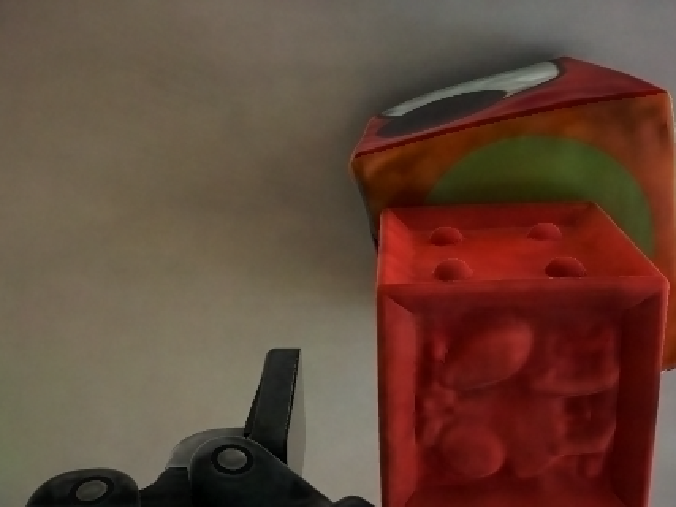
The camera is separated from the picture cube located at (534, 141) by 184 millimeters.
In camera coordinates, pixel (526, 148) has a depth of 185 millimeters.
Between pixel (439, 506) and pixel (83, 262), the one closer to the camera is pixel (439, 506).
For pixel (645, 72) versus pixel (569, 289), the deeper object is pixel (645, 72).
